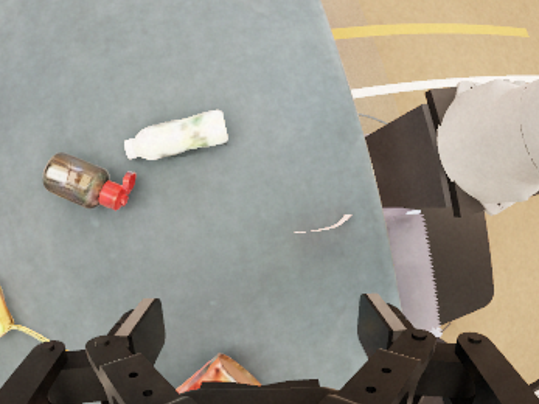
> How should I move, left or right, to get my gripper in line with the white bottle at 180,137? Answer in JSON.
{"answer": "left"}
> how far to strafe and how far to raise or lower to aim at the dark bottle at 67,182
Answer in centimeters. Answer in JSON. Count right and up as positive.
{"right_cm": -21.1, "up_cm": 4.9}
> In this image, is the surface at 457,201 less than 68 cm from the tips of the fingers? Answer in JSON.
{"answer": true}
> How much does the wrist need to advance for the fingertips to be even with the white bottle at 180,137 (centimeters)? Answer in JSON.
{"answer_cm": 23.0}
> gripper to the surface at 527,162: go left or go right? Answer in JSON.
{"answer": "right"}
